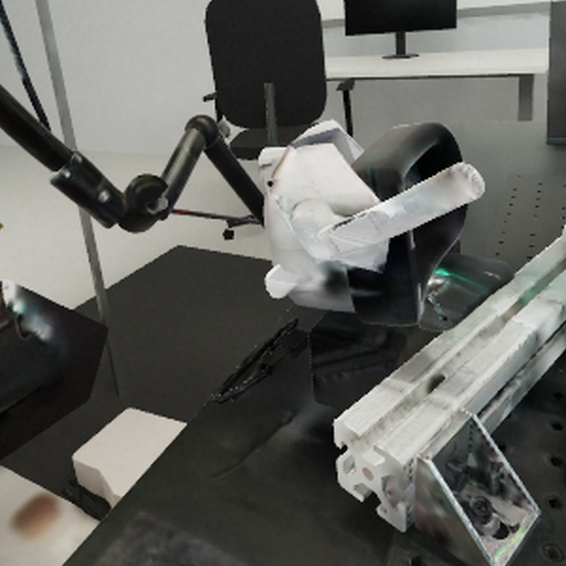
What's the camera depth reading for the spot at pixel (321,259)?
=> 303mm.
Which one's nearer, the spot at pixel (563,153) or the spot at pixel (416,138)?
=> The spot at pixel (416,138).
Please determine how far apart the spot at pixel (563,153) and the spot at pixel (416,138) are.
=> 546mm.
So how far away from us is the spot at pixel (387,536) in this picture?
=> 281mm.
